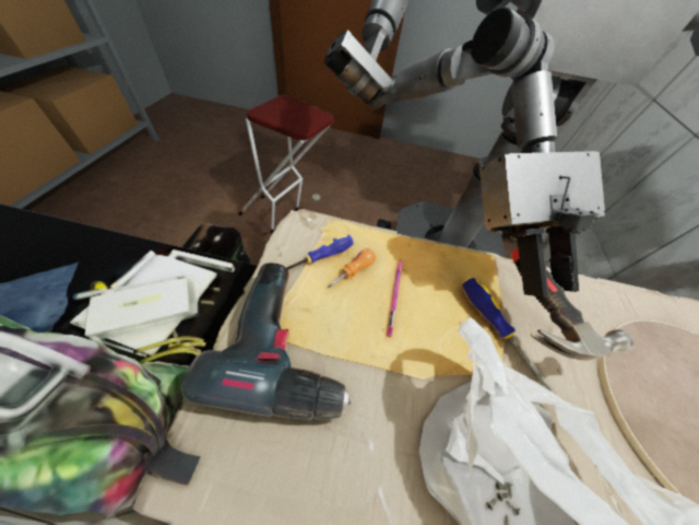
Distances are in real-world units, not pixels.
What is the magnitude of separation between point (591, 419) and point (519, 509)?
0.12 metres

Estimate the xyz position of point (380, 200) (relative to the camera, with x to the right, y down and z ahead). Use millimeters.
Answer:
(222, -439, 1869)

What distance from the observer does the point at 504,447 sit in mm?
310

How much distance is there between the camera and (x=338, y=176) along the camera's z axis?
198.8 centimetres

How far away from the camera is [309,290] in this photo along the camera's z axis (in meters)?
0.41

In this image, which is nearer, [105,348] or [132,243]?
[105,348]

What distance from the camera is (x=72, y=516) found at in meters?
0.26

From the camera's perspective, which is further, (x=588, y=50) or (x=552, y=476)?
(x=588, y=50)

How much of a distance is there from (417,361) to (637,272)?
1.25 m

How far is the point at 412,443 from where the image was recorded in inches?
12.00

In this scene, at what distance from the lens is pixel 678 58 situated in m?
1.07

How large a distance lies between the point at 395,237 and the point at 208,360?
35.8 cm

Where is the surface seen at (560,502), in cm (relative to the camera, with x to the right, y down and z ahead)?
(14.7, 16.7, 18.2)

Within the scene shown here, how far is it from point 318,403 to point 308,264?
0.22 m

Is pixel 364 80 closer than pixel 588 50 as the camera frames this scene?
Yes

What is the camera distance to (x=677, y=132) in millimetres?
1012

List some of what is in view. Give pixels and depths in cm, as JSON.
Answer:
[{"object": "pink purple pencil", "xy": [399, 275], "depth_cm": 43.8}, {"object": "blue grey cordless drill", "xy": [256, 356], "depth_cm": 30.4}, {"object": "white plastic bag", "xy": [487, 431], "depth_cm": 31.9}, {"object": "white rectangular box", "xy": [153, 304], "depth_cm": 47.2}]

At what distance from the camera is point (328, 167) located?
2.04 metres
